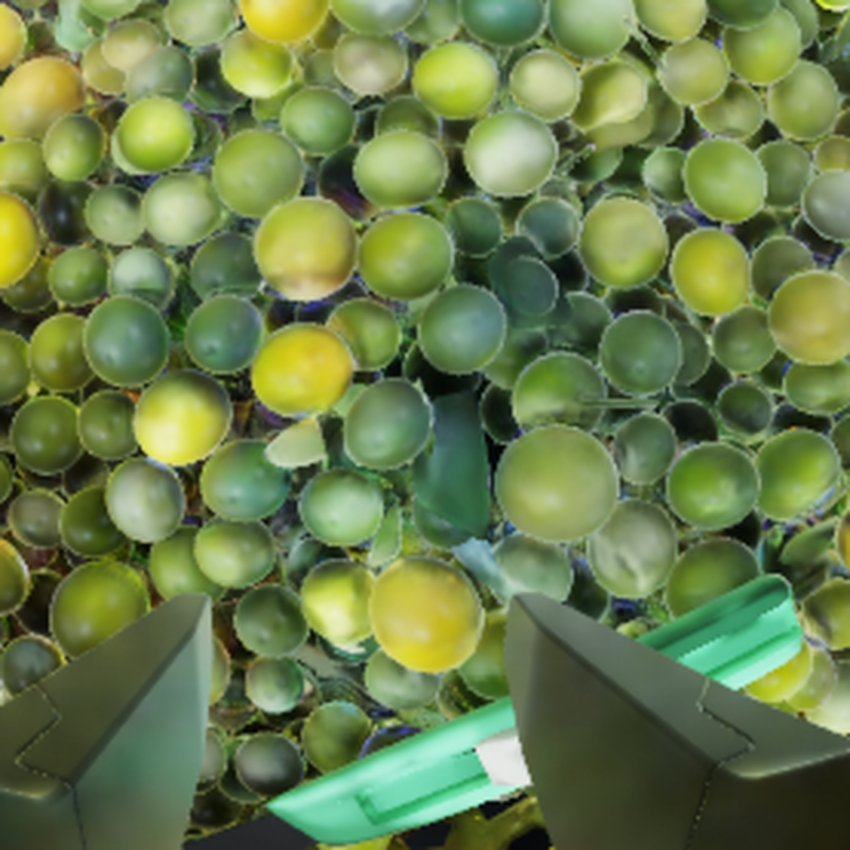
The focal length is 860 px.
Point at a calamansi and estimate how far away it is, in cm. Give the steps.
Position in the image: (556, 464)
Edges: (494, 484), (619, 484)
Span in the image = 619 - 494 = 125 px
True span ≈ 2.8 cm
Distance from the camera = focal length * true span / span in the image = 860 * 2.8 / 125 = 19.3 cm
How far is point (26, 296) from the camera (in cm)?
22.4
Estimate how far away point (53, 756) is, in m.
0.060
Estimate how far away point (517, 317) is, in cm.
20.2
